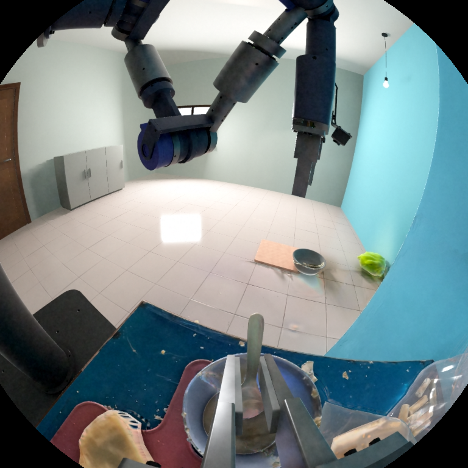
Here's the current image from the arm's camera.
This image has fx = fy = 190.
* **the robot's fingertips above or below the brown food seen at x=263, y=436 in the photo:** above
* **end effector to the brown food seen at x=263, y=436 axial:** 0.9 cm
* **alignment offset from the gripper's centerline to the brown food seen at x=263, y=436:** right by 1.6 cm, down by 9.0 cm
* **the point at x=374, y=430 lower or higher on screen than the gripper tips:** lower
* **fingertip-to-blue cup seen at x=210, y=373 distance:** 4.5 cm
